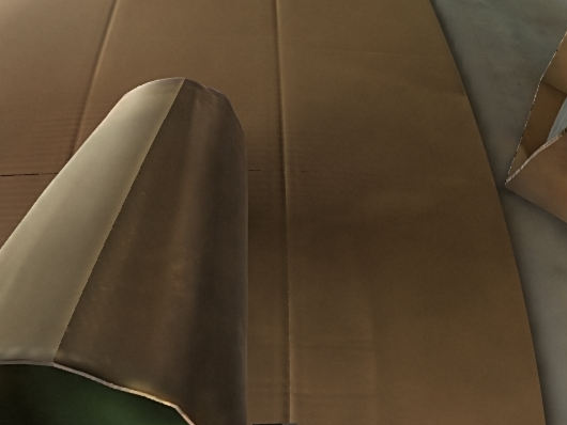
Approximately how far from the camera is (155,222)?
190mm

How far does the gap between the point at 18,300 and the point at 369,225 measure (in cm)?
35.4

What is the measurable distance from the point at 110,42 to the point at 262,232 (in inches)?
12.16

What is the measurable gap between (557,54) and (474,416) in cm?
41.4

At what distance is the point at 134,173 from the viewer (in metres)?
0.217

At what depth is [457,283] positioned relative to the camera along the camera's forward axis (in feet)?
1.414

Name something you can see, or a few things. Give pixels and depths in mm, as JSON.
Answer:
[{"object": "large brown cardboard sheet", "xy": [368, 65], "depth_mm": 580}]

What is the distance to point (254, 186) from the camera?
0.475 m

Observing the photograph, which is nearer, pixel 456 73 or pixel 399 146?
pixel 399 146

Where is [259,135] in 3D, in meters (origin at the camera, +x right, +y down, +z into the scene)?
(-0.022, -0.072, 0.510)

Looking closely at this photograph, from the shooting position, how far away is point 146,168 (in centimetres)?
22.5

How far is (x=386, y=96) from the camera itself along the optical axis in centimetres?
55.3

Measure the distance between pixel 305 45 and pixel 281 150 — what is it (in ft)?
0.532

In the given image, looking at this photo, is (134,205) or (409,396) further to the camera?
(409,396)

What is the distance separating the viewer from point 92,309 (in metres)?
0.135

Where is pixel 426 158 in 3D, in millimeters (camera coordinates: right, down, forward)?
(134, -53, 507)

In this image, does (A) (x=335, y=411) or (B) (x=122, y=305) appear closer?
(B) (x=122, y=305)

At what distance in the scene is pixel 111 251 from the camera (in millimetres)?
161
